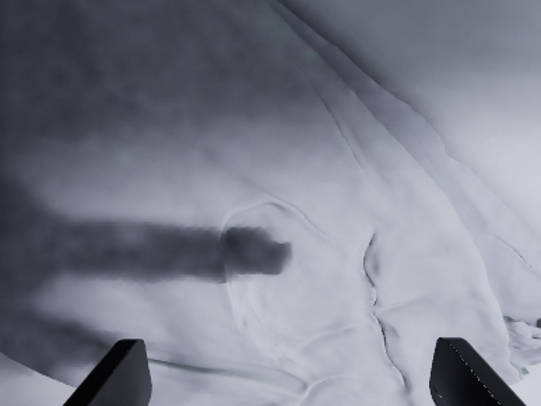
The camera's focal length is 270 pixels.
The along-axis distance from the fingertips to the spot at (442, 105) works out to 49 mm.
The fingertips would come level with the spot at (495, 95) after a forward move of 47 mm.
To grasp the spot at (442, 105), the jaws have to slide right.
